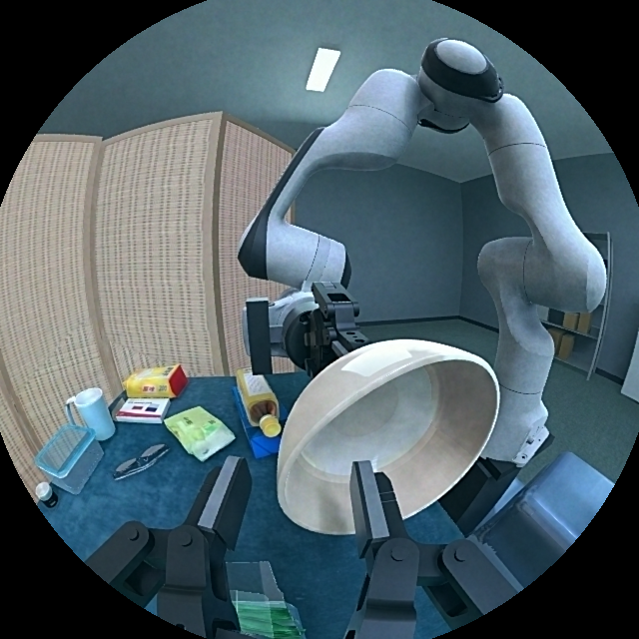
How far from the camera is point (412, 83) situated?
194mm

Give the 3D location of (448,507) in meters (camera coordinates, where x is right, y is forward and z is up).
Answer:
(0.291, 0.346, -0.424)

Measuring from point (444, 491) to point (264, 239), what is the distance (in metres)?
0.334

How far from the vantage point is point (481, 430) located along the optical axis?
98mm

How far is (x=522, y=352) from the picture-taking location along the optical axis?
25.9cm

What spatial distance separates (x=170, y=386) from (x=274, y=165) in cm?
98.0

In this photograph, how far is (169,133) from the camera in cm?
54.9

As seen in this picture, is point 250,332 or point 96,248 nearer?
point 250,332

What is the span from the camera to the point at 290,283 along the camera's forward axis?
35.2 centimetres

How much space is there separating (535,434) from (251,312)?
0.568 metres

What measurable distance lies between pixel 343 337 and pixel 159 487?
0.403m

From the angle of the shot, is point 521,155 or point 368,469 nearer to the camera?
point 368,469

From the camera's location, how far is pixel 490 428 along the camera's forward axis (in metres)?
0.092

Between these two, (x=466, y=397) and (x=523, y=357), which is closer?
(x=466, y=397)

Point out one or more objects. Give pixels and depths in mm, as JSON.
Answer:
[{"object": "light blue mug", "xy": [95, 404], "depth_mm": 297}, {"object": "white bowl", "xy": [435, 425], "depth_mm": 128}, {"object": "clear food container", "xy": [94, 451], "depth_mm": 242}]

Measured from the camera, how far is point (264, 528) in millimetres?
222

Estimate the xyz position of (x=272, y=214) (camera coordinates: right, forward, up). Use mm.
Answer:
(-66, 300, 148)

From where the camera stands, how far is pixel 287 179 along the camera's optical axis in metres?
0.277
